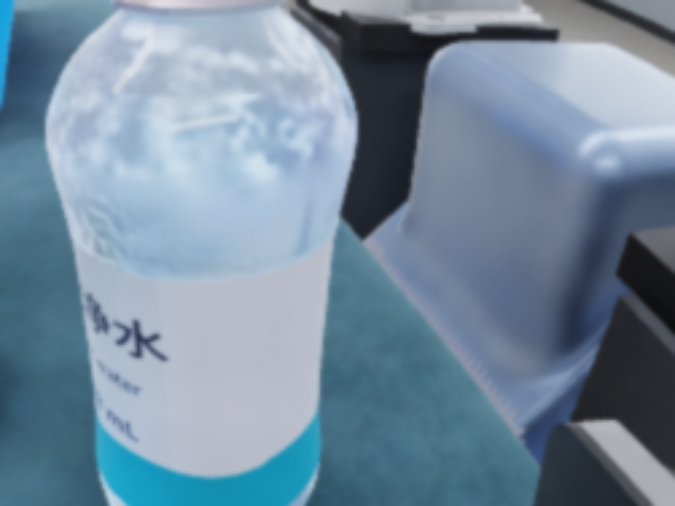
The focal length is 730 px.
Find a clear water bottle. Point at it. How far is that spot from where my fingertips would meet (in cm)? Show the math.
Where the fingertips would meet: pixel (175, 477), depth ≈ 8.5 cm
Clear water bottle: pixel (143, 146), depth ≈ 11.3 cm
Ahead = object depth − fingertip depth = 11.3 − 8.5 = 2.8 cm
Right of the fingertips ≈ -0.7 cm
Down from the fingertips ≈ -4.6 cm
Total distance = √(ahead² + right² + down²) = √(2.8² + (-0.7)² + (-4.6)²) = 5.4 cm
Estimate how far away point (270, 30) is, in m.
0.117
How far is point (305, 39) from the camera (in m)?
0.123
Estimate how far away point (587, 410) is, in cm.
33.4
